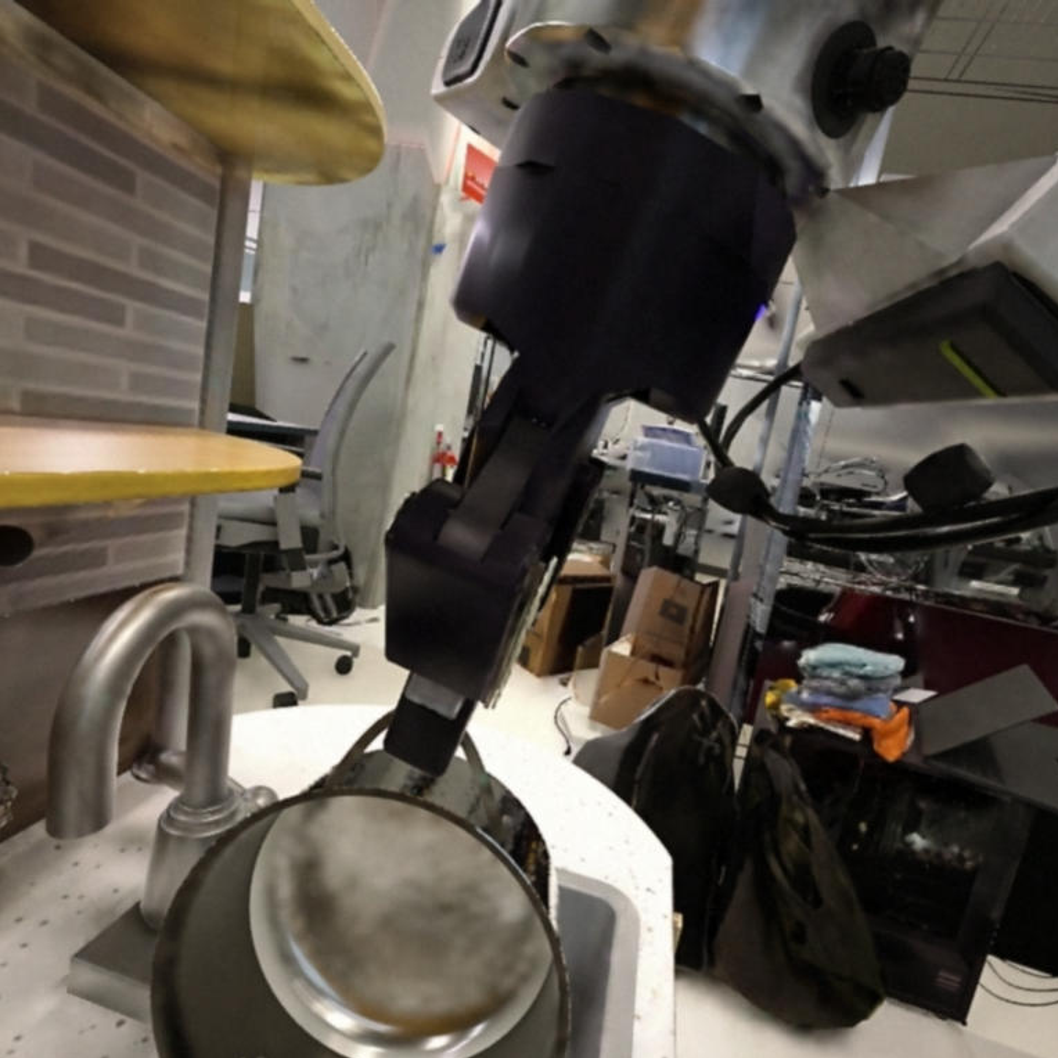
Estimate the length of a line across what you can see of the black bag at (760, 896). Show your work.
True size: about 25.5 cm
Edge pixels: (709, 917), (843, 863)
Apparent size = sqrt((843 - 709)^2 + (917 - 863)^2) = 144 px
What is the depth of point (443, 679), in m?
0.145
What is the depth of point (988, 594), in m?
1.322
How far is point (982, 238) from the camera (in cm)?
10.0
